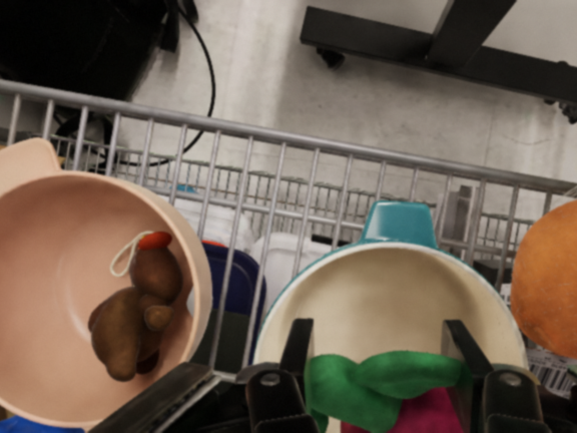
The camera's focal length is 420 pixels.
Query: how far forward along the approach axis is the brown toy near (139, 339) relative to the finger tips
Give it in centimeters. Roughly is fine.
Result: 4cm
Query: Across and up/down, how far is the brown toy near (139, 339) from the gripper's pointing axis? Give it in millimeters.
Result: 108mm left, then 19mm down
